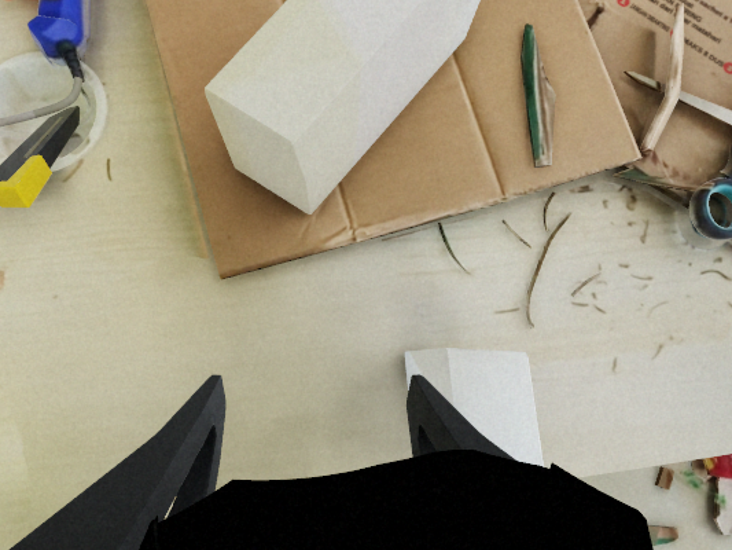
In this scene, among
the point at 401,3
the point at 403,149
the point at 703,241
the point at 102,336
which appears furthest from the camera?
the point at 703,241

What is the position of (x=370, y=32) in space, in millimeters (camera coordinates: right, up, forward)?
(0, 104, 190)

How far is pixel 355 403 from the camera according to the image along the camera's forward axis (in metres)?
0.234

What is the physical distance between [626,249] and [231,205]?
239 mm

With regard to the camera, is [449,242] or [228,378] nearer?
[228,378]

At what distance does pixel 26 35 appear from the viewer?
25.3 cm

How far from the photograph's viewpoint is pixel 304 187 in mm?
212

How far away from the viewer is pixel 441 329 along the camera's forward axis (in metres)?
0.251

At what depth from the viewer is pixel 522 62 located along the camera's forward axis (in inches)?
11.11

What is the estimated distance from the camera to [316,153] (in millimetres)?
197

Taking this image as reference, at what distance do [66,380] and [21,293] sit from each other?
0.059 m

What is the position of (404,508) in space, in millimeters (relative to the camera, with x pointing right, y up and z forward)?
(1, -10, 17)

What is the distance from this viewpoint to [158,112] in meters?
0.254

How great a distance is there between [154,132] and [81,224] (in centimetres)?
7.2

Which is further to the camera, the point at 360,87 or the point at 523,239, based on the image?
the point at 523,239

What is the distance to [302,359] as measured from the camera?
0.771ft

